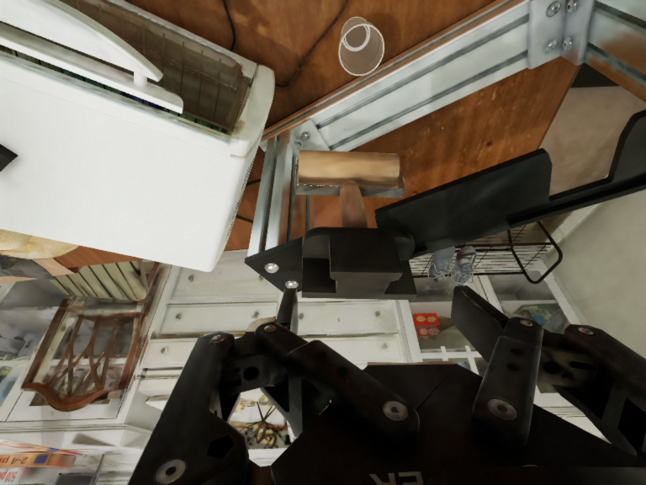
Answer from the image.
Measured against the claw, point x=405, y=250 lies right.
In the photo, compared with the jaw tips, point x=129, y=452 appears lower.
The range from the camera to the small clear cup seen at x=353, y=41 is 37 centimeters.
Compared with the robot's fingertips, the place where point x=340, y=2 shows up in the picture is higher.
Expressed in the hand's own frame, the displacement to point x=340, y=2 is 0 centimeters to the left, 26 centimeters up and 25 centimeters forward.
